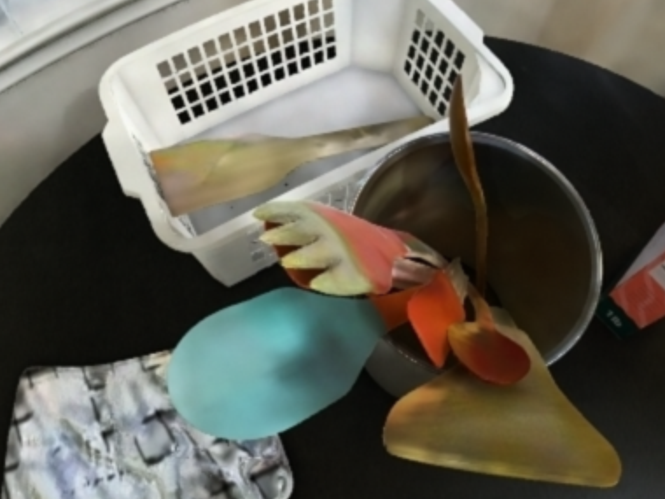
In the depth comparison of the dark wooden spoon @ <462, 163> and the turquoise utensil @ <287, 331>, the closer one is the turquoise utensil.
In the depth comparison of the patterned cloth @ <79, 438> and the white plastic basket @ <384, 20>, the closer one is the patterned cloth.
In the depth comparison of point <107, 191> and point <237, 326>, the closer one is point <237, 326>.
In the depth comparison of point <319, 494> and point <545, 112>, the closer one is point <319, 494>.
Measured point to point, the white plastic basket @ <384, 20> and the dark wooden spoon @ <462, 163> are 255 mm apart.
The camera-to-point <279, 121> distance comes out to 501 mm.
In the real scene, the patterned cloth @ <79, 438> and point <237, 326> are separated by 261 mm, point to point.
